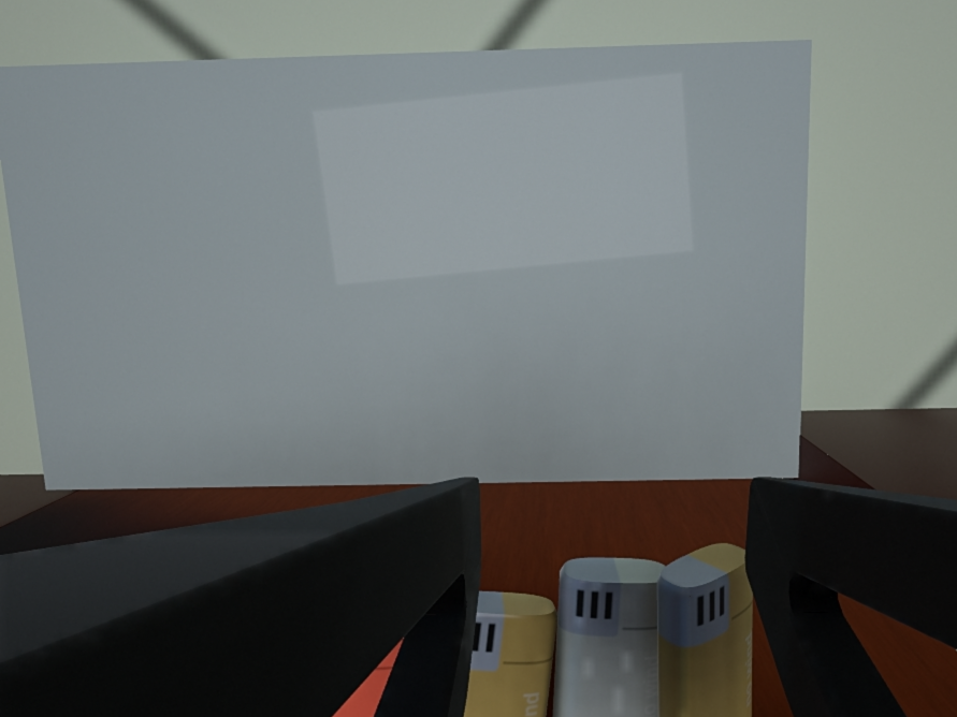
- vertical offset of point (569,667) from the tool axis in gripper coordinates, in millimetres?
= 53 down
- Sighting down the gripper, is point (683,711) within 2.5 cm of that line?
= No
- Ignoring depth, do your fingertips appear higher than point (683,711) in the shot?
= Yes
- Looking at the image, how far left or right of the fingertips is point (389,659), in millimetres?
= 44 left
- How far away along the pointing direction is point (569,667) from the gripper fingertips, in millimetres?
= 34
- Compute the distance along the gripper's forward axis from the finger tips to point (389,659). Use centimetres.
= 3.4
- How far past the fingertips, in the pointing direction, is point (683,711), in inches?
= 0.9
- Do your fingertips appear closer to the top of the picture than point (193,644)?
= Yes
